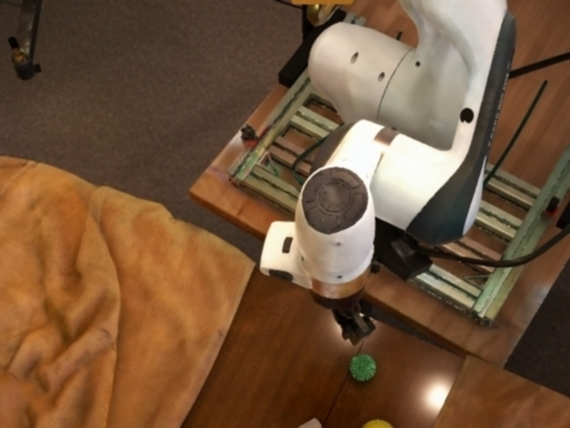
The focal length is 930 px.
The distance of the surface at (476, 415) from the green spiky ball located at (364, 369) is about 18 centimetres.
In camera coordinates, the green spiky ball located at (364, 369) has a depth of 137 centimetres.
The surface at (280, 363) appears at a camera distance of 142 centimetres.
